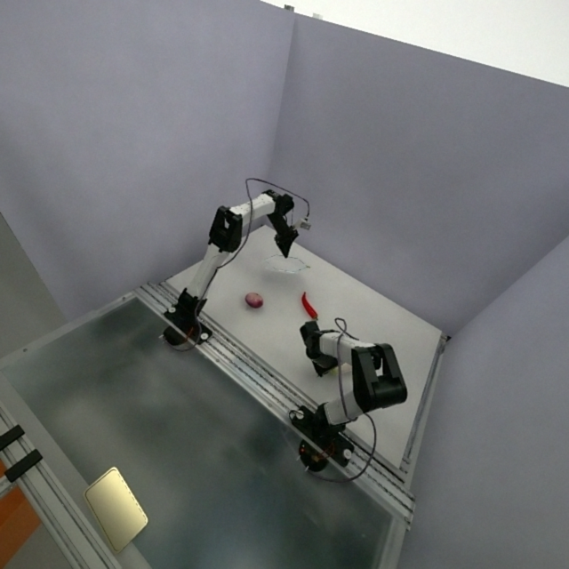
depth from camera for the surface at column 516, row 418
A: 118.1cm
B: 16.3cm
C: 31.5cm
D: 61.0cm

D: 61.0cm

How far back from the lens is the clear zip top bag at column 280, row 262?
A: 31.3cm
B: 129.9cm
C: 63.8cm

B: 129.9cm

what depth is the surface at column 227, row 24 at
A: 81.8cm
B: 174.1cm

A: 81.8cm

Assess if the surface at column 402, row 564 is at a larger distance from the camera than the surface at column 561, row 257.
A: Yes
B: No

B: No

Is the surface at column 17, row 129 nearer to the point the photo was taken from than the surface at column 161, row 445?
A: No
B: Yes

B: Yes

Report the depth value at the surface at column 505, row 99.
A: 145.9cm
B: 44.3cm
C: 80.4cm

C: 80.4cm

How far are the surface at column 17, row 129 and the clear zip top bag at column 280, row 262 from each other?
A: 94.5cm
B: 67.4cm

A: 94.5cm

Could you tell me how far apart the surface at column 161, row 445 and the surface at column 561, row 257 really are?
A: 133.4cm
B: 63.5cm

A: 133.4cm

